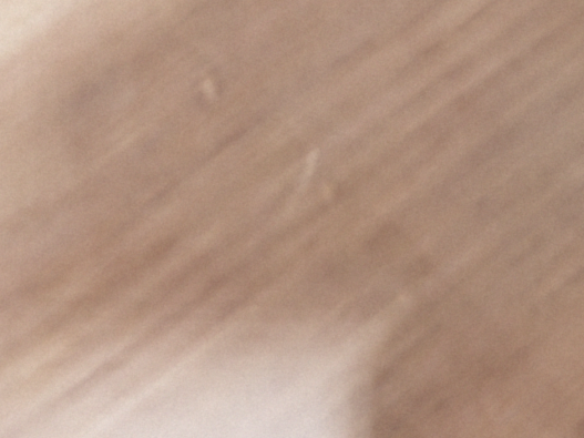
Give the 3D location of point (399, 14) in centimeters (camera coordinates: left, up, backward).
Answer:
(-1.8, 3.4, -14.0)

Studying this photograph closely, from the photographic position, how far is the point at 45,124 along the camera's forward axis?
0.456 feet

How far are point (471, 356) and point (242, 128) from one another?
0.170 ft

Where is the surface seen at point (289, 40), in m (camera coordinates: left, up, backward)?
(0.000, 0.030, -0.140)

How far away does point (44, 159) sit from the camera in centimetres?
13.8

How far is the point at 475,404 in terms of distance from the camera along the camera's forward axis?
133 mm

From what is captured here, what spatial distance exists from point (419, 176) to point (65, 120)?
0.058 meters

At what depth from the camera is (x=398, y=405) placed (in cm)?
13.3

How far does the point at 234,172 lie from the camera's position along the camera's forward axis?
0.452 feet

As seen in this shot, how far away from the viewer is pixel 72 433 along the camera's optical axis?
0.437 ft

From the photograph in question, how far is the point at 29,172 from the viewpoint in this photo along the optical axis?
138mm

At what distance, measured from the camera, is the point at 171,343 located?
13.5 centimetres

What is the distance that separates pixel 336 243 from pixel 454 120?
0.093ft

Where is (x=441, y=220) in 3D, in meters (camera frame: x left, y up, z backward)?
(-0.024, 0.000, -0.136)

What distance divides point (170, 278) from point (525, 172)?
0.060 meters

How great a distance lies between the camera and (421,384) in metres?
0.133

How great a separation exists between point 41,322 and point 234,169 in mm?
39

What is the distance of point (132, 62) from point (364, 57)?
0.038m
